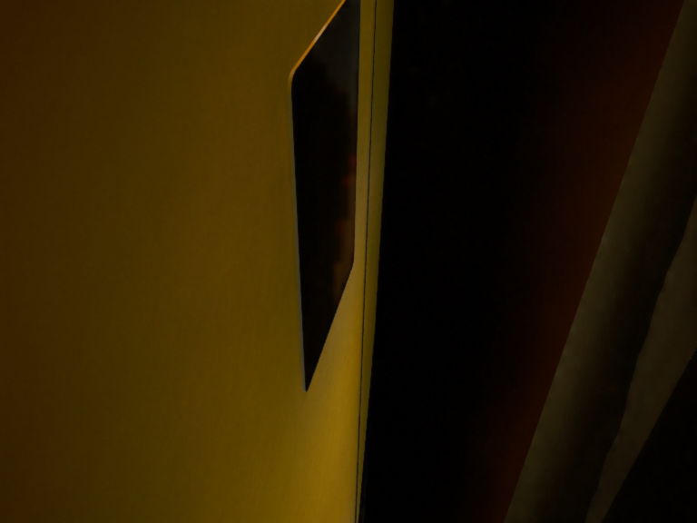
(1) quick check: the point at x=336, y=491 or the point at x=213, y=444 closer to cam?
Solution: the point at x=213, y=444
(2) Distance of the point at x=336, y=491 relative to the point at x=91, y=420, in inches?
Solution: 11.3 in
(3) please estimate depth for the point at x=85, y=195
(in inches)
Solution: 3.1 in
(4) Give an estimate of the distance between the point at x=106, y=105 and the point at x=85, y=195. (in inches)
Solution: 0.5 in
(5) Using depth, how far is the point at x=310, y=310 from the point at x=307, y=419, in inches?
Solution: 2.1 in
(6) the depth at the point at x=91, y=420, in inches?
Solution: 3.5 in
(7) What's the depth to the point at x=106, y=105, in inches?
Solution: 3.2 in
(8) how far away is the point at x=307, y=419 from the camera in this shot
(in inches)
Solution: 9.5 in
